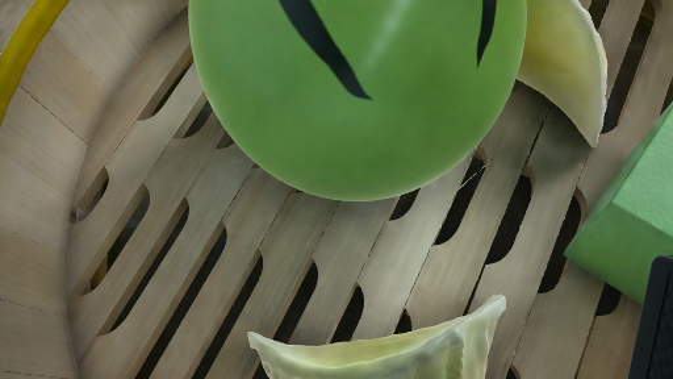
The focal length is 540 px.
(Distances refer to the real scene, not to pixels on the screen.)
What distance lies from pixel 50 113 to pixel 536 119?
134 mm

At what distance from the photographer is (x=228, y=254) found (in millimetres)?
146

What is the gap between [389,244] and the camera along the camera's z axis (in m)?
0.14

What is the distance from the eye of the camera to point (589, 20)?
0.13m

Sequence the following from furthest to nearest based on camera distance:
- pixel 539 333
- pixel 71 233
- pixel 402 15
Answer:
pixel 71 233, pixel 539 333, pixel 402 15

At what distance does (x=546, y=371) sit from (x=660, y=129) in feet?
0.20

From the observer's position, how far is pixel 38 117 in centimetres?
14.3

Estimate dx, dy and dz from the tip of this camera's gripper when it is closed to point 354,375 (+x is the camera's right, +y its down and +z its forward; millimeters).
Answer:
(8, 18, 33)

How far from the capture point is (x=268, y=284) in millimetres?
142

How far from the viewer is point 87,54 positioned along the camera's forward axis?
0.16 m

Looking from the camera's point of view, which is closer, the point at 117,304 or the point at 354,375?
the point at 354,375

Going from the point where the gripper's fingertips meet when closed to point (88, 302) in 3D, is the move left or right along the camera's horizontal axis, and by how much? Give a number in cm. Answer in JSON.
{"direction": "left", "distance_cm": 6.2}

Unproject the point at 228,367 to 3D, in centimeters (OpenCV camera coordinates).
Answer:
(-2.7, 4.4, 13.4)

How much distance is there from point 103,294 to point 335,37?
99 millimetres

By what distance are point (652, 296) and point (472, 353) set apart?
0.05 metres

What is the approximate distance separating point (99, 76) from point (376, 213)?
0.305 ft

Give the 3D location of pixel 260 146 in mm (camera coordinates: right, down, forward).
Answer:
(-15, -8, 107)

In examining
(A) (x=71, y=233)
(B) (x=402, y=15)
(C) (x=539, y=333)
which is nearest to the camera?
(B) (x=402, y=15)

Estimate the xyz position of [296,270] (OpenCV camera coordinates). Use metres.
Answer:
(-0.010, 0.021, 0.142)

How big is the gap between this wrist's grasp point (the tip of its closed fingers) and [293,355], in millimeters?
50

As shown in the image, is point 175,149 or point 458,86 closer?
point 458,86

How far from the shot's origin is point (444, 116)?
10.0 cm

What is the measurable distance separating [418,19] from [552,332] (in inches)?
3.26

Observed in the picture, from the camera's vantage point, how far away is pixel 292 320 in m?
0.16

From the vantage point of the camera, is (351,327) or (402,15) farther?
(351,327)

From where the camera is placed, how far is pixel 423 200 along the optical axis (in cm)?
14.6

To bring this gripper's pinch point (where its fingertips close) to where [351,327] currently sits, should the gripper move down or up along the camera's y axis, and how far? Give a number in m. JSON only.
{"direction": "down", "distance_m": 0.024}
